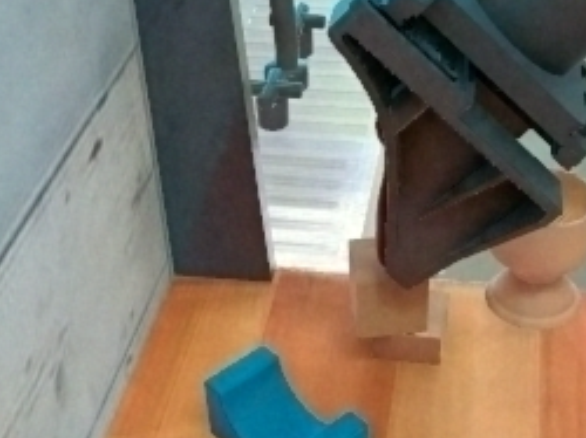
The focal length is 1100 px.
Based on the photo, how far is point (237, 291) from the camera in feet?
1.654

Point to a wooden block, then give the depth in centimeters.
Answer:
(413, 345), 45.3 centimeters

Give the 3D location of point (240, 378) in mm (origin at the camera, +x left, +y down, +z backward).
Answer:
(20, 60, -417)

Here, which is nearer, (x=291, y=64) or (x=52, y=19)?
(x=52, y=19)

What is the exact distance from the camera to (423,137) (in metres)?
0.376

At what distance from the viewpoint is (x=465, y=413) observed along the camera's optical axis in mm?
435

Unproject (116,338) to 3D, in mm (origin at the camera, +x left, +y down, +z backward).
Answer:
(70, 47, -442)

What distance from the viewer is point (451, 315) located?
484mm

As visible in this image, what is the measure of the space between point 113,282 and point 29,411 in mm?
83

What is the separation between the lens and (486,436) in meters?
0.425

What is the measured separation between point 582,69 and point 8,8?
198 mm

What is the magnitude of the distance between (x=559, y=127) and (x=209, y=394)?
0.539 feet

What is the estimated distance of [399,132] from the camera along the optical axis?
0.376m

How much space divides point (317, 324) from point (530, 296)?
9.4 centimetres

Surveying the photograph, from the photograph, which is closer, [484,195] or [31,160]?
[31,160]

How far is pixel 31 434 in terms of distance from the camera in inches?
14.38

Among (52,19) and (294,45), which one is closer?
(52,19)

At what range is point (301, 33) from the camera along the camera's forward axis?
0.672m
